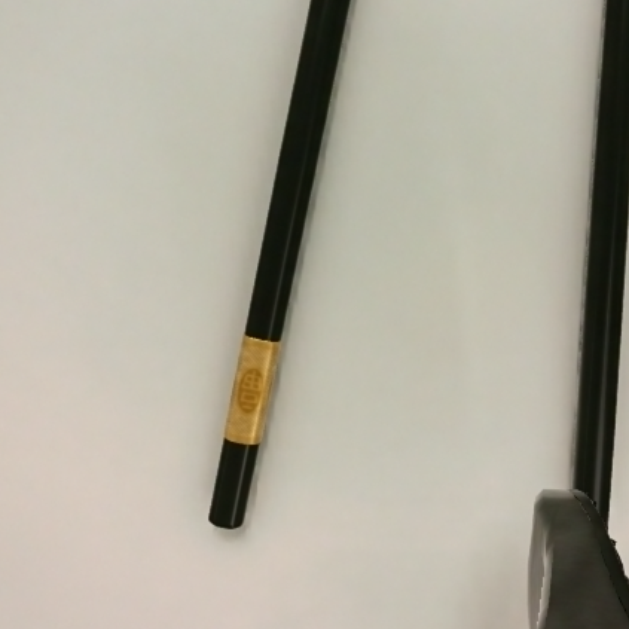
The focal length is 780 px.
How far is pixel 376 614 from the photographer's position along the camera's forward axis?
16.1 centimetres

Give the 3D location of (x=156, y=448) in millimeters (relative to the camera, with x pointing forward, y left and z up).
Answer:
(156, 29, -25)

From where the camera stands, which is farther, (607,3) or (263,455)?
(263,455)

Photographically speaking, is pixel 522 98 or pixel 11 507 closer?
pixel 522 98

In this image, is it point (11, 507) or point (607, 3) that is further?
point (11, 507)

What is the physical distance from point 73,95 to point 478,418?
9.5 centimetres

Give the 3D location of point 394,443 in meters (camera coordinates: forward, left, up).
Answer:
(0.153, -0.016, -0.025)

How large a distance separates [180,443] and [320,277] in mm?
42

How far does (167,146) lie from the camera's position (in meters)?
0.143

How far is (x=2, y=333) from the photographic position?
0.501ft

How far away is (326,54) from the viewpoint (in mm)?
131

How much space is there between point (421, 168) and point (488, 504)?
6.7 centimetres

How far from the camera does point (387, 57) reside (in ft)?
0.448

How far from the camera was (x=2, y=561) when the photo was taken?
6.41 inches

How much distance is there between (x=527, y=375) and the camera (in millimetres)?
148

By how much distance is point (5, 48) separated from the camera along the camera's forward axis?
14.1 cm

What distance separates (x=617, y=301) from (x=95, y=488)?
4.12 inches

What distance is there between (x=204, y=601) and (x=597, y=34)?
0.132 m

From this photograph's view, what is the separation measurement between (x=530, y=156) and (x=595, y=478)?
61mm

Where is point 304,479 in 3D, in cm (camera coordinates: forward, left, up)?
(15.5, 0.2, -3.2)

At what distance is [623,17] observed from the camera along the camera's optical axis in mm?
126
